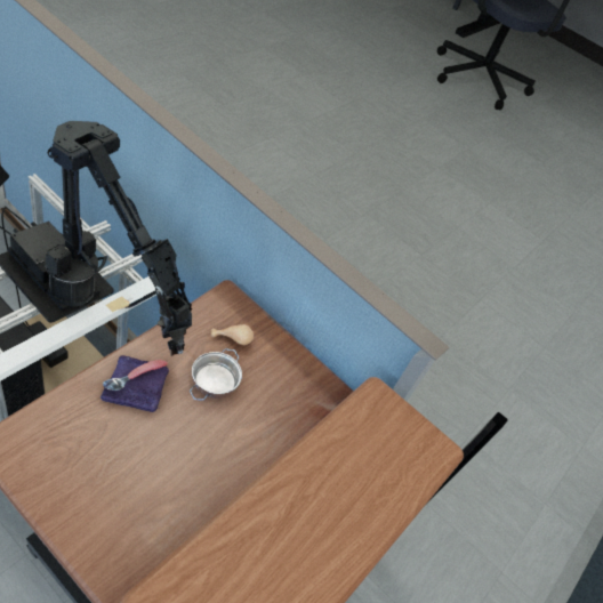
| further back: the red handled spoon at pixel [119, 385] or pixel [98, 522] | The red handled spoon at pixel [119, 385] |
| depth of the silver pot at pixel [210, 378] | 1.2 m |
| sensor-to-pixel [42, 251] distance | 1.2 m |
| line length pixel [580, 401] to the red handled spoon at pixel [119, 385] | 1.8 m |
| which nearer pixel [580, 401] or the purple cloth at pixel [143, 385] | The purple cloth at pixel [143, 385] |
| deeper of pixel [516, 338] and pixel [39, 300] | Pixel [516, 338] |
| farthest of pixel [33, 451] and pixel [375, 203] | Pixel [375, 203] |
